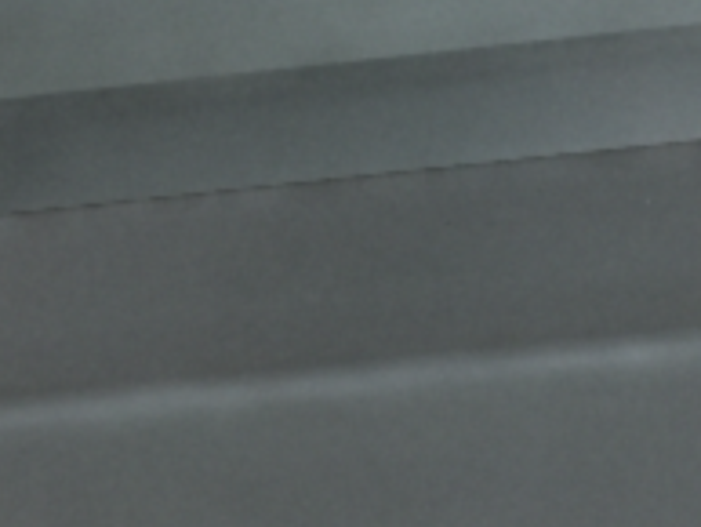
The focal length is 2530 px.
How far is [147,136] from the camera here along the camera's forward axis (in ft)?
1.572

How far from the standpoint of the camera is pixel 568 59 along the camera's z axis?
0.481 m

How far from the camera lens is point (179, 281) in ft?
0.267

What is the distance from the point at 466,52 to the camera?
0.489 meters

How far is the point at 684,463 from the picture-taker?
0.255ft

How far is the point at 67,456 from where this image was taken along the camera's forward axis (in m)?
0.078

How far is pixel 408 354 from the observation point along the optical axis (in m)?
0.076

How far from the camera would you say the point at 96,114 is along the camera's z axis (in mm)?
489

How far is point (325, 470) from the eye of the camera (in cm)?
7.8
